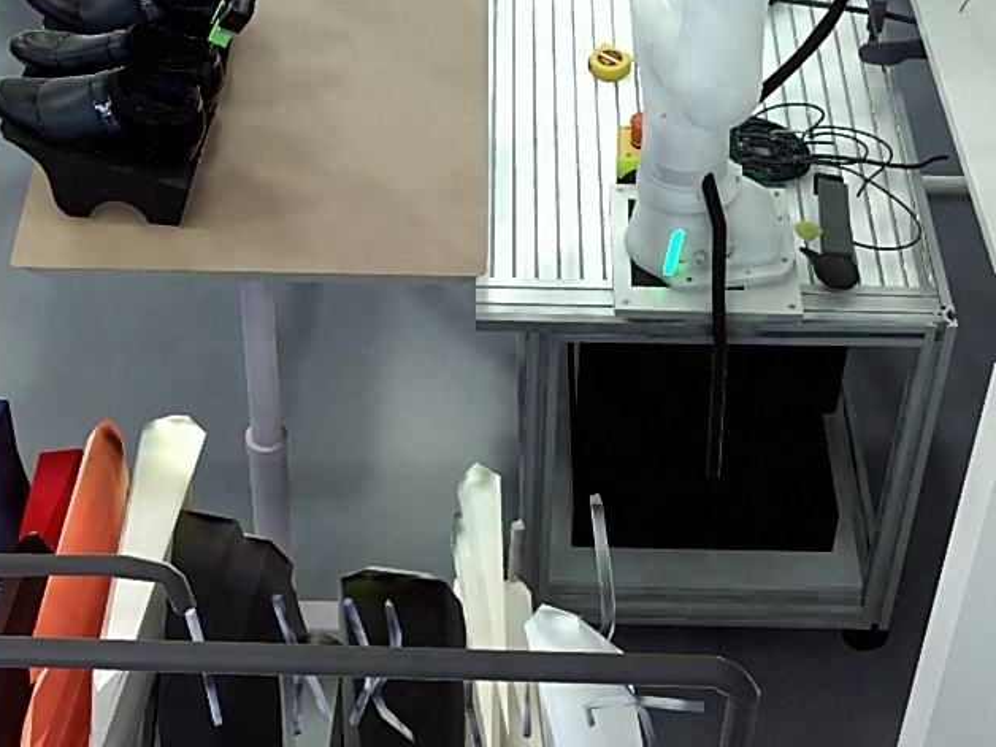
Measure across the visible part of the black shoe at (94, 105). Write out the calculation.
True span ≈ 10.2 cm
Edge pixels: (88, 152), (100, 71)
Span in pixels = √((100 - 88)² + (152 - 71)²) = 82 px
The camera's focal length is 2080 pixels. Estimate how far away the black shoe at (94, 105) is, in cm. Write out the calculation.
Depth = focal length × true span / span in pixels = 2080 × 10.2 / 82 = 258.7 cm
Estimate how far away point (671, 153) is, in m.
2.620
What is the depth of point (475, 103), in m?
2.831
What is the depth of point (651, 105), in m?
2.624
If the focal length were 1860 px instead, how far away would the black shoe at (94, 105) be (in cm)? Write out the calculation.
Depth = focal length × true span / span in pixels = 1860 × 10.2 / 82 = 231.4 cm
